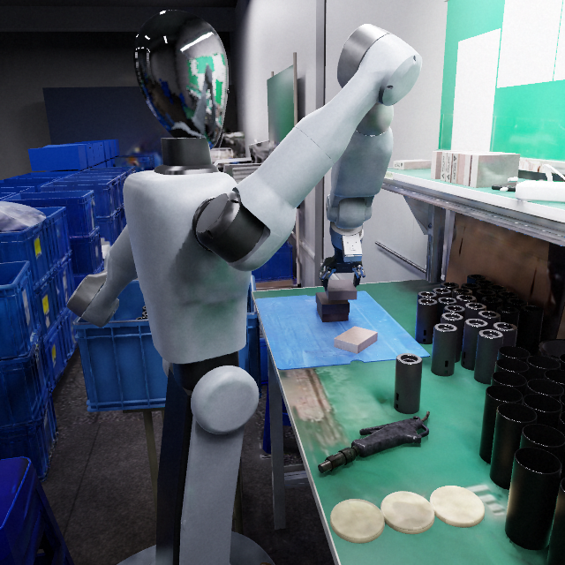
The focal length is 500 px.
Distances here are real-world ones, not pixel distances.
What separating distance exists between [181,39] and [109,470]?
6.360 feet

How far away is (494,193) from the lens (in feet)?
3.188

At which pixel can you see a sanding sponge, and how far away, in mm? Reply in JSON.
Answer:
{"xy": [338, 291], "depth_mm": 1285}

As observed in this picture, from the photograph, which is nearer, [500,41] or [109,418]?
[500,41]

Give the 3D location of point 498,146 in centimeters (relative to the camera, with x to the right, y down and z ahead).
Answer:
(55.1, -34.6, 128.6)

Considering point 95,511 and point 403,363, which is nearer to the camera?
point 403,363

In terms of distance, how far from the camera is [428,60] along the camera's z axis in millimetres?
1781

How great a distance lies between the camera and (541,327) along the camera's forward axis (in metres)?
1.201

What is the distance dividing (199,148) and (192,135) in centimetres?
2.7

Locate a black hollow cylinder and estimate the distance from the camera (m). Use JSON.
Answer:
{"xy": [540, 465], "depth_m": 0.656}

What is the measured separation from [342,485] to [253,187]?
1.571ft

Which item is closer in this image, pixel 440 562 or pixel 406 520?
pixel 440 562

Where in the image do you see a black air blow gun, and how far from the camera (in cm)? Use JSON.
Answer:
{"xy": [410, 429], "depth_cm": 86.6}

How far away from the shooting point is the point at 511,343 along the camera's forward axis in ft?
3.473

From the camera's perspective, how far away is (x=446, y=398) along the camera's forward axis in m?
0.998

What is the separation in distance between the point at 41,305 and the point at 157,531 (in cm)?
159.4

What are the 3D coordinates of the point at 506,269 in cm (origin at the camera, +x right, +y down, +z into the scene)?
(59.6, -3.4, 134.1)

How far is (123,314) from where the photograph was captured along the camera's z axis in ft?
6.194

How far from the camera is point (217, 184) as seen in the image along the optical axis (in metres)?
0.911

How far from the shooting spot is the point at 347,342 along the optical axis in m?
1.203
